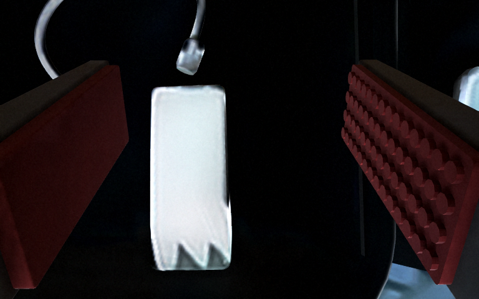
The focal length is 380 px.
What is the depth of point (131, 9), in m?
0.179
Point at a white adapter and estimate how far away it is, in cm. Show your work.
Pixel: (188, 195)
Edge pixels: (188, 85), (191, 270)
Size in pixels = sqrt((191 - 188)^2 + (270 - 85)^2) = 185 px
Real size: about 7.4 cm
Distance from the camera = focal length * real size / size in pixels = 380 * 7.4 / 185 = 15.2 cm
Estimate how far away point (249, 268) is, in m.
0.165
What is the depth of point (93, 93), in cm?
8.0
